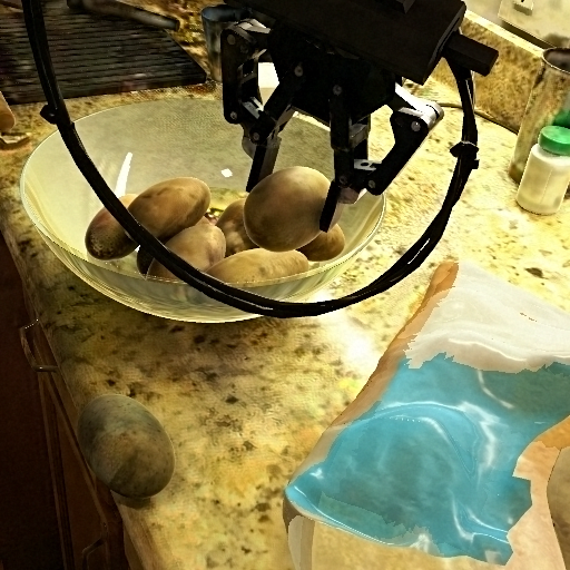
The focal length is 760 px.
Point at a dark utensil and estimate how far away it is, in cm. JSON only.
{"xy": [121, 7], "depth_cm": 111.6}
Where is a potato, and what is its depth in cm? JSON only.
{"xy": [119, 457], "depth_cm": 46.3}
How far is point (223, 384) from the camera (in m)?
0.576
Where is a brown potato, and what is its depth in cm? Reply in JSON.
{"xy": [267, 214], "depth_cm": 46.8}
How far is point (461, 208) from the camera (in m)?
0.817
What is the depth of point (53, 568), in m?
1.306
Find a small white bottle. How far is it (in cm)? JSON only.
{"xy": [546, 187], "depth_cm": 80.1}
